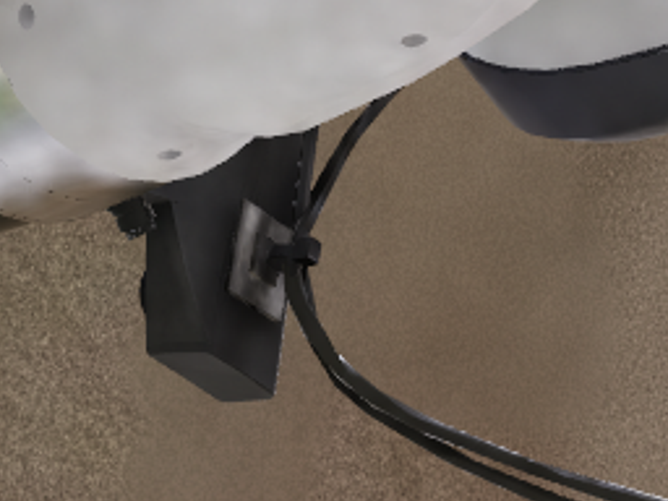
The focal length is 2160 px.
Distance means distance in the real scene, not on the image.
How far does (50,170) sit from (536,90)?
124mm

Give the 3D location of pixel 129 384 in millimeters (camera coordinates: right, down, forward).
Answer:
(-124, 82, 1310)

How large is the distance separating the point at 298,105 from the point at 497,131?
0.972m

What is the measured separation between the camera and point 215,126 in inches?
19.05

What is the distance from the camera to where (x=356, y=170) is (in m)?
1.399

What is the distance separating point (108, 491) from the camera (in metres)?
1.284

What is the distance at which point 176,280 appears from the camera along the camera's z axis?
0.578 metres

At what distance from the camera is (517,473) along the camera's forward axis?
135.4cm

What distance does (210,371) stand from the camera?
58.8cm

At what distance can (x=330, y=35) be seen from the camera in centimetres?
44.1

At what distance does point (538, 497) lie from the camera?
58.3 centimetres

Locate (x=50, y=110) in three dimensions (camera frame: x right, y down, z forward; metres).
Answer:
(-0.065, -0.032, 0.498)

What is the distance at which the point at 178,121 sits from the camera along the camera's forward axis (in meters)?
0.489

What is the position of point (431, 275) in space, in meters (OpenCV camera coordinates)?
(0.061, 0.016, 1.386)
